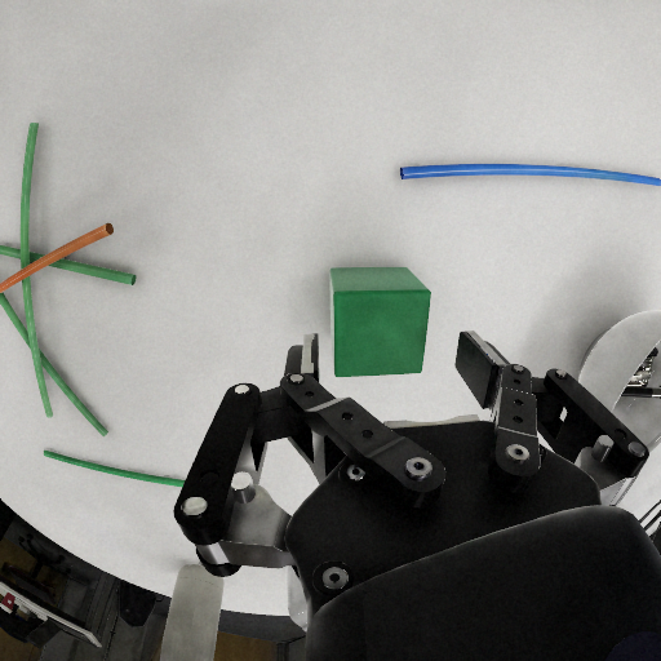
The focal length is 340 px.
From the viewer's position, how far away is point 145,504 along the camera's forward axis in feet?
1.009

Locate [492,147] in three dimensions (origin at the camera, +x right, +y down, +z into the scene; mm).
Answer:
(103, -116, 175)

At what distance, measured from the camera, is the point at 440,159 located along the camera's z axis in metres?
0.179

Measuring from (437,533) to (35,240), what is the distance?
0.981ft

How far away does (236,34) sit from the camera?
5.50 inches

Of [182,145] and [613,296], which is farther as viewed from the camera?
[613,296]

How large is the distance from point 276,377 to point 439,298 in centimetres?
12.7

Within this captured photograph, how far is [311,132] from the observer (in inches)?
6.72

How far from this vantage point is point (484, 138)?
17.3 cm

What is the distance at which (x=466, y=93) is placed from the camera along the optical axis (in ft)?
0.526

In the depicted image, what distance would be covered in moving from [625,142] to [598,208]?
0.225 ft

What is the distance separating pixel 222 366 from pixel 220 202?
11.4 centimetres

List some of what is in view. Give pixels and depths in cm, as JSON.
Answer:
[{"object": "green straw", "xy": [101, 429], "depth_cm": 25.0}, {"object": "green stick", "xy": [83, 465], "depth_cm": 27.2}, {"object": "green block", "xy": [387, 322], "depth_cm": 17.0}, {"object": "orange stick", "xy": [41, 262], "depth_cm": 16.6}, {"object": "blue stick", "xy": [511, 168], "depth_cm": 17.3}]

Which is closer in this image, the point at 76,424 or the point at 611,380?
the point at 611,380

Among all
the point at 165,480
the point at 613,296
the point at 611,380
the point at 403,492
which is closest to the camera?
the point at 403,492

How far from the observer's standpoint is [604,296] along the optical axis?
0.222 meters

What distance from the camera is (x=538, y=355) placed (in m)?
0.243

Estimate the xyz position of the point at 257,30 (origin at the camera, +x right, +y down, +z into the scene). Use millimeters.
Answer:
(-43, -177, 140)
